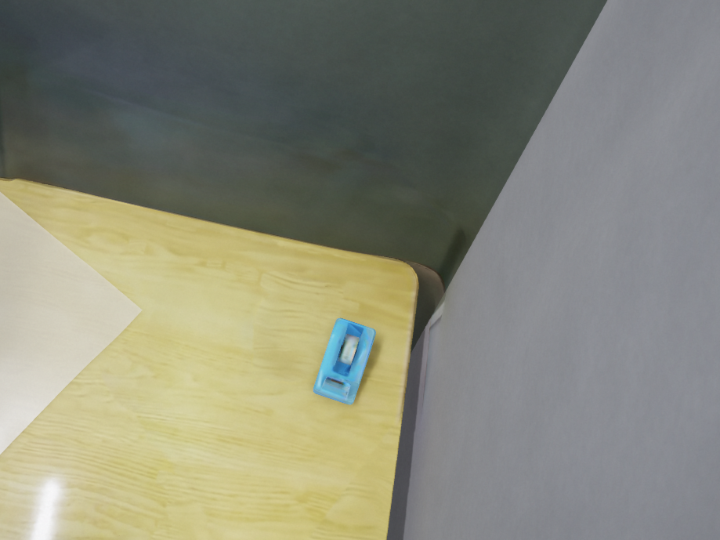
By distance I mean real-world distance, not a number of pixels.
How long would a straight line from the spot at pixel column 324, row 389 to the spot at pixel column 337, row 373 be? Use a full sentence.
Measured point to point, the spot at pixel column 324, row 389 and the spot at pixel column 337, row 373 are 3 cm apart.
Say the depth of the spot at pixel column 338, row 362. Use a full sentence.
From where the picture was taken, the spot at pixel column 338, row 362 is about 122 cm away.
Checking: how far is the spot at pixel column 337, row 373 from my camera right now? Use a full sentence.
The spot at pixel column 337, row 373 sits 119 cm from the camera.
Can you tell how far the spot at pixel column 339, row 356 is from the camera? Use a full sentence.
From where the picture was taken, the spot at pixel column 339, row 356 is about 118 cm away.
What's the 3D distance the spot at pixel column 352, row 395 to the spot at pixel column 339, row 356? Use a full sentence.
The spot at pixel column 352, row 395 and the spot at pixel column 339, row 356 sit about 5 cm from each other.
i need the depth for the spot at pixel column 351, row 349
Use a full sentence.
The camera is separated from the spot at pixel column 351, row 349 by 118 cm.
